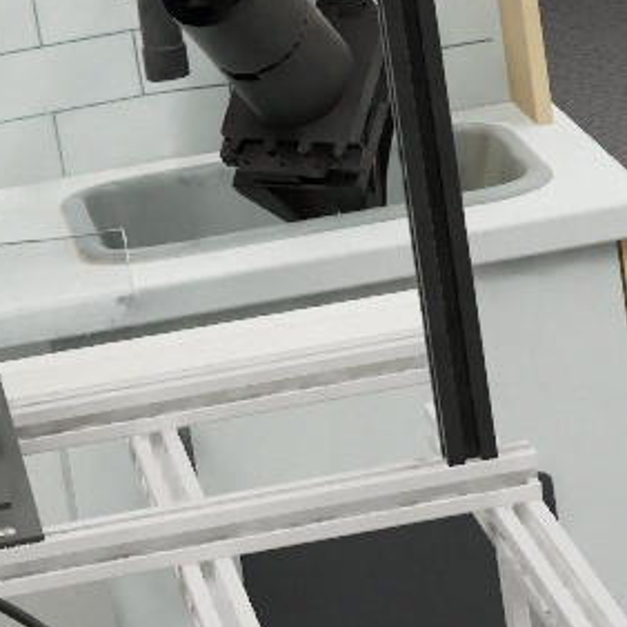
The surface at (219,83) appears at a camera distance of 2.22 meters.
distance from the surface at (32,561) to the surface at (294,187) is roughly 0.49 meters
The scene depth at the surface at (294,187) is 2.02 meters.
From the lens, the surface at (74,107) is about 2.21 meters away.
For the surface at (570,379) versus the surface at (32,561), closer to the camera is the surface at (32,561).
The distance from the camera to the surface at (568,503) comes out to 2.01 meters.
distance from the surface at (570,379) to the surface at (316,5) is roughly 0.23 meters
